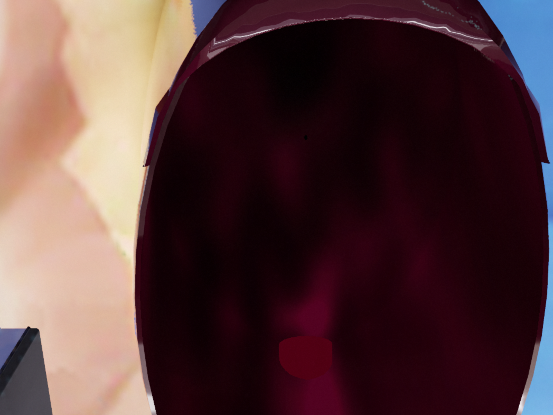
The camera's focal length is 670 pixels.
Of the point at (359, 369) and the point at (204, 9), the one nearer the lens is the point at (204, 9).
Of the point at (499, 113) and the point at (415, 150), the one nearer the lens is the point at (499, 113).
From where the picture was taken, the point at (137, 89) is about 241 millimetres away.
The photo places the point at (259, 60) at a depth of 232 millimetres.
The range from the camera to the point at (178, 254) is 242 millimetres.
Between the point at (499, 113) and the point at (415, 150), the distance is 106 millimetres.
